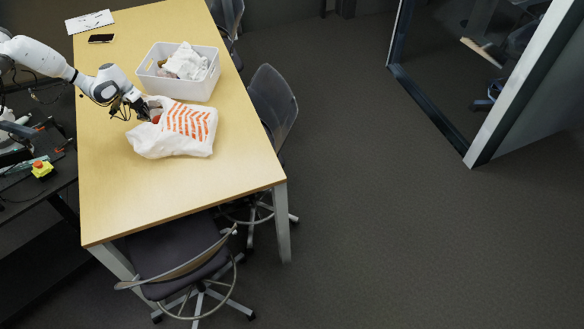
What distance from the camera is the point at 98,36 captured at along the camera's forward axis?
7.877 feet

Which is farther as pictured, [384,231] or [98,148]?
[384,231]

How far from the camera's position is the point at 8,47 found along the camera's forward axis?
54.02 inches

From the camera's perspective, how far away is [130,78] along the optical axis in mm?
2163

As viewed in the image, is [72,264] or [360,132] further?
[360,132]

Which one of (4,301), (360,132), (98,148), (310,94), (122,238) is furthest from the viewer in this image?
(310,94)

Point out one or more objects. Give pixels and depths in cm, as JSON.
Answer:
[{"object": "white rectangular sheet", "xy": [81, 20], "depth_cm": 253.3}, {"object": "chair", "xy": [185, 253], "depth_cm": 175.1}, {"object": "black phone", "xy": [109, 37], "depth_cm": 238.7}, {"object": "stop button", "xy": [46, 167], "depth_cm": 173.3}, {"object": "white plastic bag", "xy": [178, 129], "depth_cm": 173.4}]

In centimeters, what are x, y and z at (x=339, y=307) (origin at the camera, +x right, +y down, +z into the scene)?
(29.9, 89.7, 231.3)

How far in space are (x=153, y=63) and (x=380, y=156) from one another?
6.099 ft

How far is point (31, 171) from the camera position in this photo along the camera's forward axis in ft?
5.708

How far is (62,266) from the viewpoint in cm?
231.5

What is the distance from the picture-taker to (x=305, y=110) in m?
3.381

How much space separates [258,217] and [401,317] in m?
1.170

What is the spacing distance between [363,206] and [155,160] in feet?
5.184

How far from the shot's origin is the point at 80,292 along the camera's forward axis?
240.2 centimetres

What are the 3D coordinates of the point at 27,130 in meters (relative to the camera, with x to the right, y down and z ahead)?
(-0.993, -0.127, 1.382)

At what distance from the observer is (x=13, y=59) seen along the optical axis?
1386mm

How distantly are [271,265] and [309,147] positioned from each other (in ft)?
3.531
